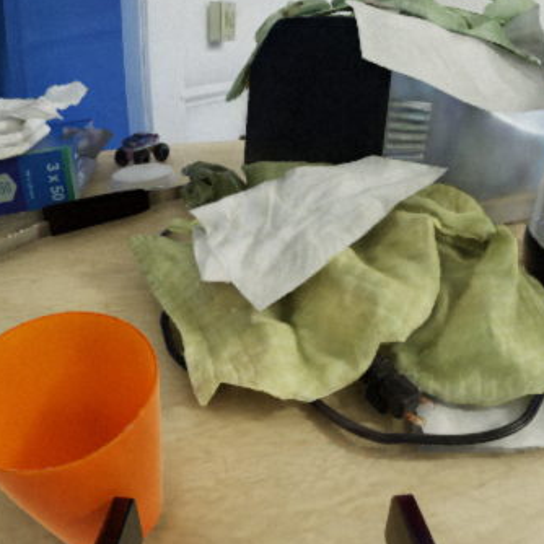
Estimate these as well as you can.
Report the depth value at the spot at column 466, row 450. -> 19.8 centimeters, roughly.
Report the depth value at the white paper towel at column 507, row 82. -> 27.3 centimeters, roughly.
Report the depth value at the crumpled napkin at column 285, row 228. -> 25.5 centimeters, roughly.
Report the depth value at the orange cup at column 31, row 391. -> 15.6 centimeters, roughly.
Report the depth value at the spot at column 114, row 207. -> 42.1 centimeters, roughly.
